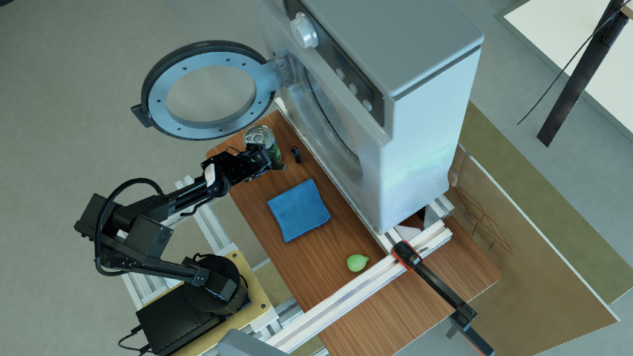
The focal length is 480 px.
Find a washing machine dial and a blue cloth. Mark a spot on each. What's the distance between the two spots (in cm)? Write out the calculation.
Washing machine dial: at (301, 35), depth ≈ 64.9 cm
Blue cloth: at (287, 208), depth ≈ 103.2 cm
Offset across the image ≈ 23.7 cm
Depth offset = 103.2 − 64.9 = 38.3 cm
Total distance = √(offset across the image² + depth offset²) = √(23.7² + 38.3²) = 45.0 cm
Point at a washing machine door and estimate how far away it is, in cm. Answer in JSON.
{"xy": [213, 90], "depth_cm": 88.7}
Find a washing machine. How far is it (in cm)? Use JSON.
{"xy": [398, 81], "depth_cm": 55.5}
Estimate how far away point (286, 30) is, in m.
0.73
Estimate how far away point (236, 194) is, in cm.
106.2
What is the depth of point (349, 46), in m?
0.58
